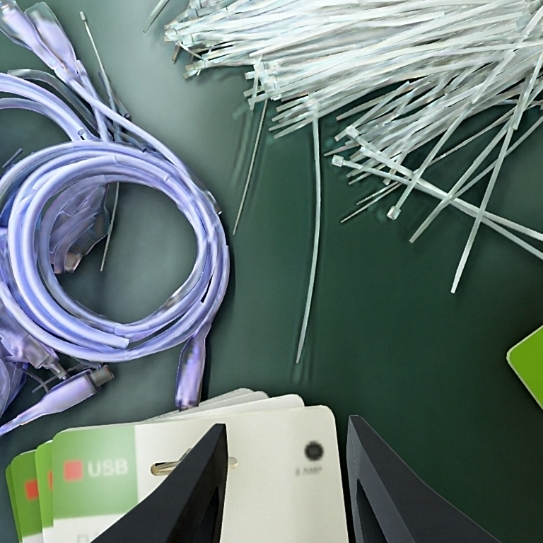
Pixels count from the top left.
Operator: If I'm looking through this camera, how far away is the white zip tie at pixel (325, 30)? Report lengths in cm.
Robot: 16.5 cm
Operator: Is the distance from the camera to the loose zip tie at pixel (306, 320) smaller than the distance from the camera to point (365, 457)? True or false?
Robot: False
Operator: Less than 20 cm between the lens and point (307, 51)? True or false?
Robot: True
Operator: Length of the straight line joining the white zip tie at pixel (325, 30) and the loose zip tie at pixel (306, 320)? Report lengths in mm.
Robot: 121 mm
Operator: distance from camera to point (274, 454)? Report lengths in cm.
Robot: 14.0 cm
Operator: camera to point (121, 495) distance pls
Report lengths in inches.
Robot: 5.5 in
